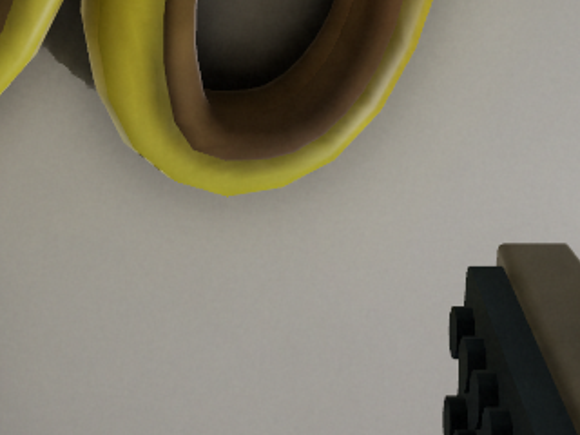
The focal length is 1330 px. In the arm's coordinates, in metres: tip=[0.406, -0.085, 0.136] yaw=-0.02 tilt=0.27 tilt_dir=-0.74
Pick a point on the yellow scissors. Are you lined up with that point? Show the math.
Yellow scissors: pixel (265, 129)
Where the gripper would land: (119, 87)
Offset right in the image: about 0.014 m
Offset up in the image: about -0.006 m
Image right, in the arm's axes = (cos(yaw), sin(yaw)) = (cos(-0.02), sin(-0.02)) = (1.000, -0.020)
Image up, in the arm's axes = (-sin(yaw), cos(yaw)) = (0.020, 1.000)
Move = offset right * image right + offset up * image up = 0.014 * (1.000, -0.020) + (-0.006) * (0.020, 1.000) = (0.014, -0.006) m
Goal = tip + move = (0.406, -0.085) + (0.014, -0.006) = (0.420, -0.091) m
Distance to move = sqrt(0.014^2 + (-0.006)^2) = 0.015 m
Lined up (within 0.02 m)? 0.015 < 0.02, so yes
